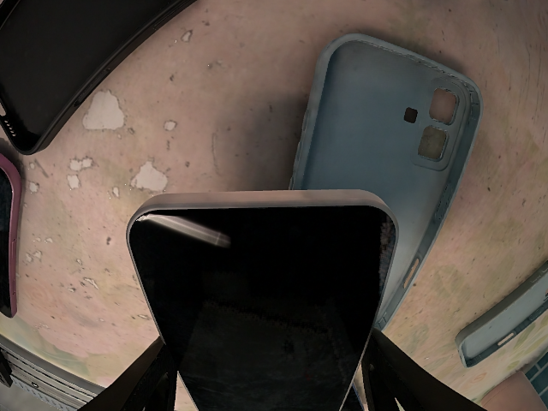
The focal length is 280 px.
distance from camera to pixel (91, 379)? Roughly is fine. Answer in a sentence.
Along the camera's viewing axis, pixel (91, 379) is 19 centimeters out.
Which is the more distant of pixel (335, 23) and the light blue phone case near (379, 159)? Answer in a sentence.
As for pixel (335, 23) and the light blue phone case near (379, 159), the farther away is the light blue phone case near (379, 159).
Please estimate how far the light blue phone case near (379, 159) lies from the black phone near (213, 291). Roughly is fine. Answer in a sentence.
The actual distance between the light blue phone case near (379, 159) and the black phone near (213, 291) is close to 8 centimeters.
Tell me the distance from the viewpoint to the black phone near (213, 291). Roughly is fine. Answer in a sentence.
The black phone near (213, 291) has a depth from the camera of 7 centimeters.
Can you tell if pixel (276, 160) is more than 30 centimeters away from the camera? Return a boolean.
false
What is the depth value of pixel (316, 137)? Roughly is fine. Answer in a sentence.
The estimated depth of pixel (316, 137) from the camera is 10 centimeters.
